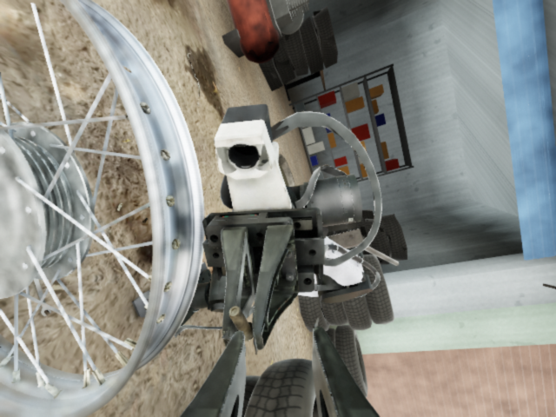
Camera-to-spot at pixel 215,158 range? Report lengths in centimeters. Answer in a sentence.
I'd estimate 126.8 centimetres.

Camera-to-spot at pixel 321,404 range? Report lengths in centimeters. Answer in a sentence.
I'd estimate 7.6 centimetres.

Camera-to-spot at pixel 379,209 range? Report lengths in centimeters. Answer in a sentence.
I'd estimate 23.2 centimetres.

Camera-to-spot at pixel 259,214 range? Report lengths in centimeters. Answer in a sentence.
I'd estimate 19.0 centimetres.

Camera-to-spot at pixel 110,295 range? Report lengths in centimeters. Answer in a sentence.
I'd estimate 58.0 centimetres.

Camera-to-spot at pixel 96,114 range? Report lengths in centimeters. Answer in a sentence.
I'd estimate 66.7 centimetres.

